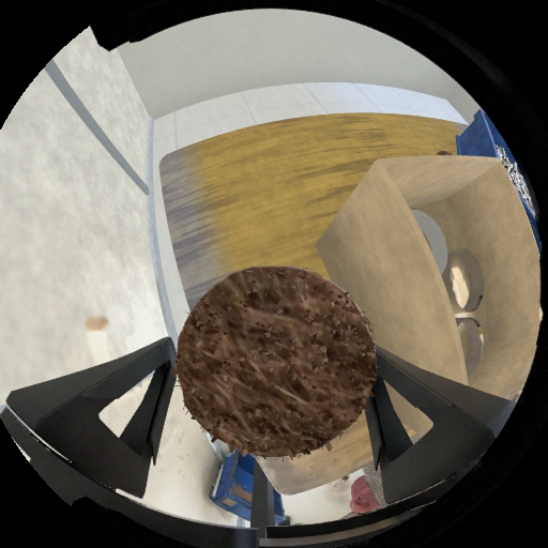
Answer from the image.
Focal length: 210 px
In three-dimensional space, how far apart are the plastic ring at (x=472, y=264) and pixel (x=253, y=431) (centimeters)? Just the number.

33.4

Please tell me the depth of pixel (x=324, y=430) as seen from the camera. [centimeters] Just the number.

7.1

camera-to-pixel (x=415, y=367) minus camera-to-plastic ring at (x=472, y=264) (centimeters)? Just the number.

-14.8

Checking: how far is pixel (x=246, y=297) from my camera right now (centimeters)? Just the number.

8.0

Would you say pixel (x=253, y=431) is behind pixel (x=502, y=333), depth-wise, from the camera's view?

no

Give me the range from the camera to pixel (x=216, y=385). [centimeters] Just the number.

7.2

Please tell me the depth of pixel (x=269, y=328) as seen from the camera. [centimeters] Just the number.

7.9

